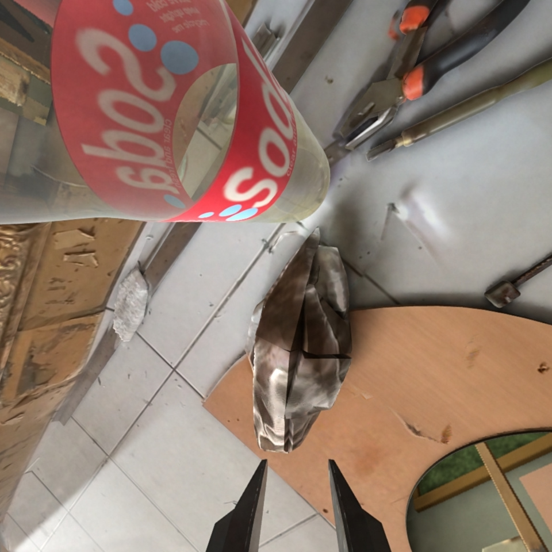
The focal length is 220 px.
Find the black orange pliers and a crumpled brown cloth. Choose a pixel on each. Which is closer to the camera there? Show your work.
Black orange pliers: at (502, 15), depth ≈ 16.6 cm
Crumpled brown cloth: at (298, 304), depth ≈ 21.5 cm
Depths: 16.6 < 21.5
Closer: black orange pliers
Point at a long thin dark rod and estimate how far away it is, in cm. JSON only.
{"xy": [504, 294], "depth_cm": 20.6}
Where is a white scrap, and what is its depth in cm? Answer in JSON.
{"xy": [133, 311], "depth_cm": 34.1}
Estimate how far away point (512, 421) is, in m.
0.23
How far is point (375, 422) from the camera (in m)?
0.27
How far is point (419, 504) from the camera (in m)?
0.27
